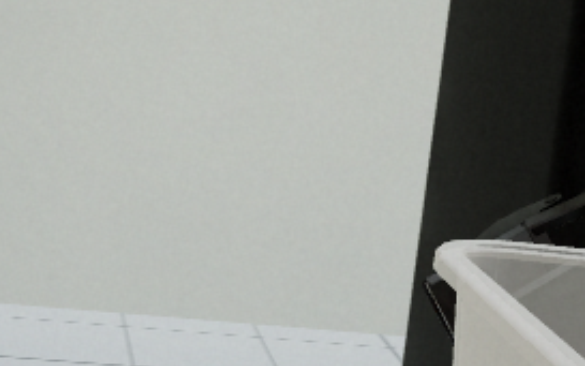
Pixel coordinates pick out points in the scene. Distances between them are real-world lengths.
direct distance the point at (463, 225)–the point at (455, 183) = 28mm
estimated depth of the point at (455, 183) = 888mm
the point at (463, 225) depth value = 873mm
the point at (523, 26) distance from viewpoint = 816mm
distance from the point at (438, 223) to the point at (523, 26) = 145mm
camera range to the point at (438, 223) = 908mm
